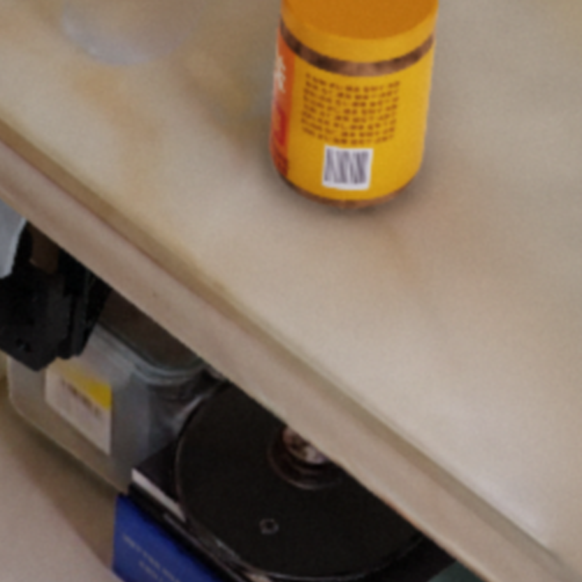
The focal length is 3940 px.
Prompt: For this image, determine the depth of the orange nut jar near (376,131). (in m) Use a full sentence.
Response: The depth of the orange nut jar near (376,131) is 1.91 metres.

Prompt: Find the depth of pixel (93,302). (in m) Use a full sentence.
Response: Measured from the camera, pixel (93,302) is 2.18 metres away.

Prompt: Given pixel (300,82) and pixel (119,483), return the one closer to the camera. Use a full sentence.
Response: Between pixel (300,82) and pixel (119,483), the lens is nearest to pixel (300,82).

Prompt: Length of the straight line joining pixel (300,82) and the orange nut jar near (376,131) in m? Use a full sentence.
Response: The direct distance between pixel (300,82) and the orange nut jar near (376,131) works out to 0.04 metres.

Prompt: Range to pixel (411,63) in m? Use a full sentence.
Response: The distance from the camera to pixel (411,63) comes out to 1.89 metres.

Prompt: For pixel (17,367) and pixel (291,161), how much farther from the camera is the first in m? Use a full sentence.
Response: The extra depth of pixel (17,367) over pixel (291,161) is 0.35 metres.

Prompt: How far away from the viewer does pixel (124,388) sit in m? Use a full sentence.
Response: Looking through the camera, pixel (124,388) is about 2.20 metres away.

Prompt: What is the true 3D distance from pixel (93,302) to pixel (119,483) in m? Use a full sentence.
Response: The distance from pixel (93,302) to pixel (119,483) is 0.14 metres.

